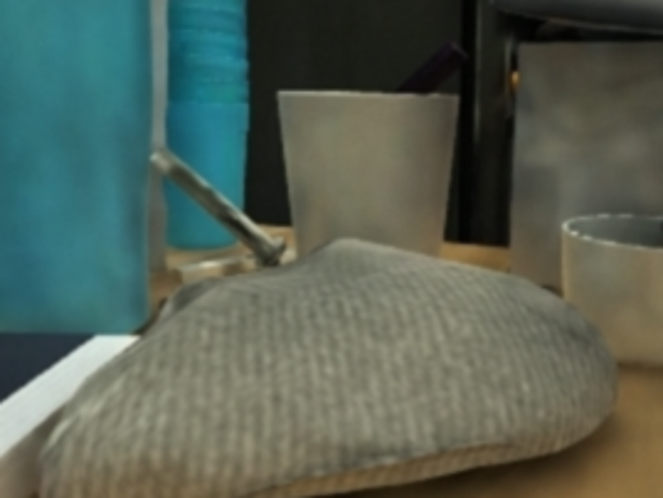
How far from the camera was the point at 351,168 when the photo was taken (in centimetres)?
31.3

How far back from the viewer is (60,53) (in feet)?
0.901

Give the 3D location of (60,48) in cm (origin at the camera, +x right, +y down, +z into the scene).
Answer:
(-10.6, -8.3, 27.4)

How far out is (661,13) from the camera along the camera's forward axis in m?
0.281

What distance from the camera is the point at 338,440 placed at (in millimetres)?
172

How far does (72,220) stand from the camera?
29.6cm

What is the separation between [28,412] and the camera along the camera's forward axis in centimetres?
21.2

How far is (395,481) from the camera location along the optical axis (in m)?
0.173

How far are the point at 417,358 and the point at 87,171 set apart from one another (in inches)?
6.99

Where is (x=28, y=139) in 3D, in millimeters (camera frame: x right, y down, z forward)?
(-120, -46, 281)

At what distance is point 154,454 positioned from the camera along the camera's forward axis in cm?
16.9

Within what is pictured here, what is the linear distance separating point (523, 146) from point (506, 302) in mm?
199
